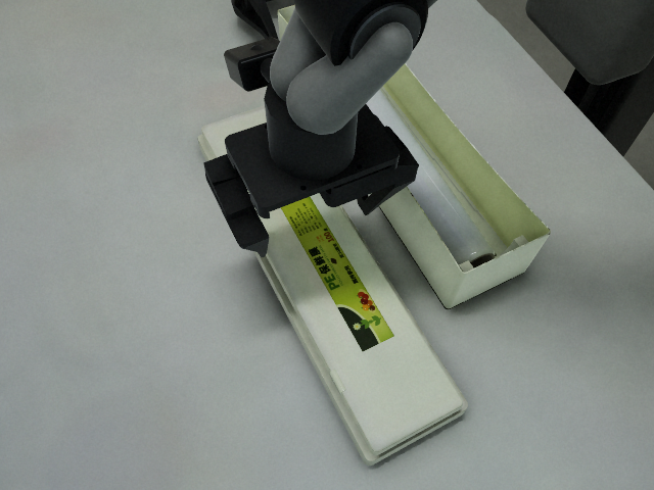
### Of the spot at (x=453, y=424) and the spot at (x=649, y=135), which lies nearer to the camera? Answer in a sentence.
Pretty sure it's the spot at (x=453, y=424).

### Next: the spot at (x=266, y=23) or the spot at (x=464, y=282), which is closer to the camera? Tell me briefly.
Going with the spot at (x=464, y=282).

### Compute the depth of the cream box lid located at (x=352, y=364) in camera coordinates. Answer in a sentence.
It's 0.438 m away.

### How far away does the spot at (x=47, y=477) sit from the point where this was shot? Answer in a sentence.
It's about 0.422 m away.

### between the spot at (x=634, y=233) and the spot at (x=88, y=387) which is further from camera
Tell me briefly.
The spot at (x=634, y=233).

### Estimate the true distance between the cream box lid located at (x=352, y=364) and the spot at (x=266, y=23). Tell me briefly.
Around 0.372 m.

